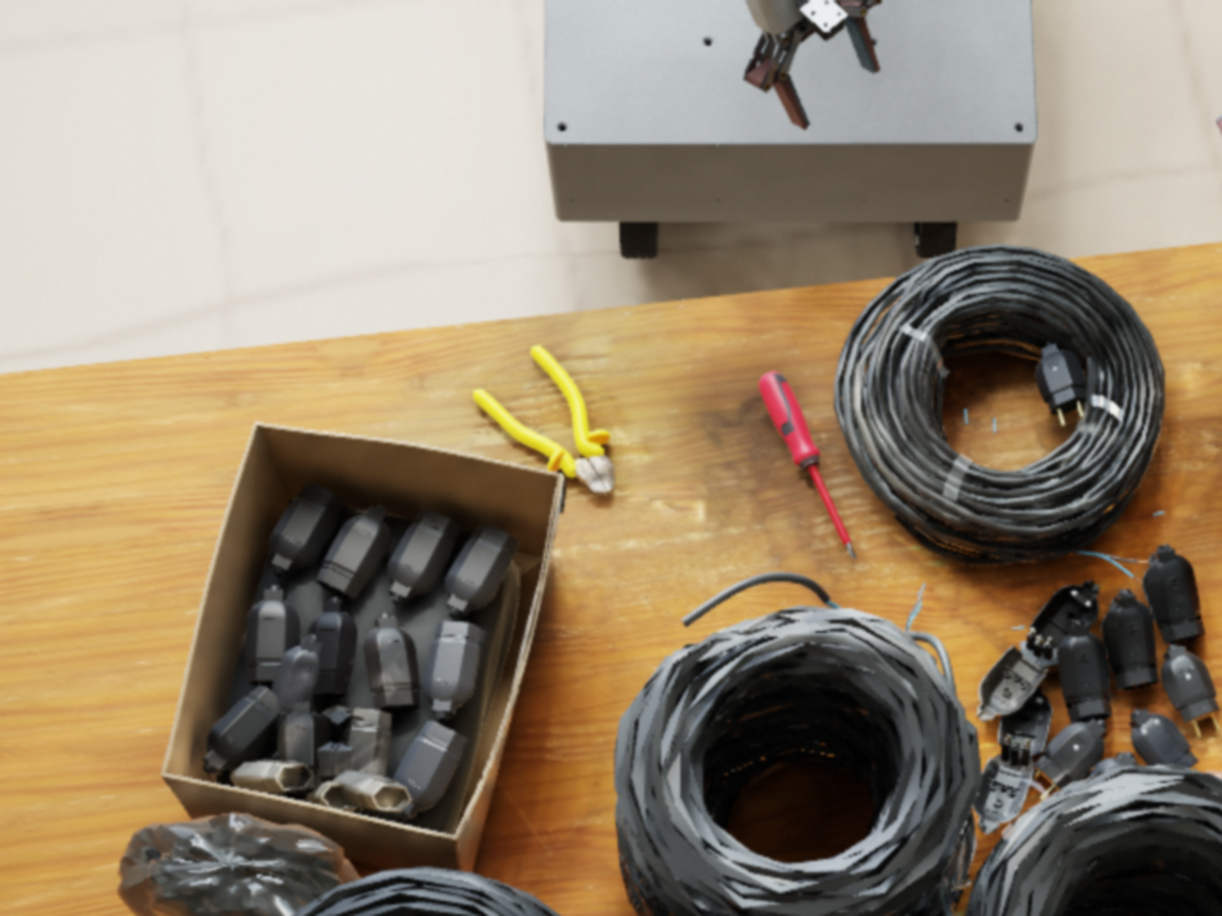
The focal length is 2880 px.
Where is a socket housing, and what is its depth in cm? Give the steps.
Pixel: (365, 544)
Opposite edges: (334, 592), (383, 505)
Size in pixels = √((383 - 334)² + (592 - 505)²) = 100 px
Real size ≈ 8.9 cm
Distance from the camera = focal length × real size / size in pixels = 2880 × 8.9 / 100 = 256.3 cm
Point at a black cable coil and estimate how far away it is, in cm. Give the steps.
Pixel: (1063, 506)
Opposite edges: (865, 308), (1137, 490)
Size in pixels = √((1137 - 865)² + (490 - 308)²) = 327 px
Real size ≈ 31.1 cm
Distance from the camera = focal length × real size / size in pixels = 2880 × 31.1 / 327 = 273.9 cm
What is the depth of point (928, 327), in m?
2.65
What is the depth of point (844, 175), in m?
3.32
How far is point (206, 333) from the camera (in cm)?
354.4
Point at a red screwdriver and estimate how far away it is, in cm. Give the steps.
Pixel: (789, 432)
Opposite edges: (766, 372), (853, 546)
Size in pixels = √((853 - 766)² + (546 - 372)²) = 195 px
Real size ≈ 18.7 cm
Distance from the camera = focal length × real size / size in pixels = 2880 × 18.7 / 195 = 276.2 cm
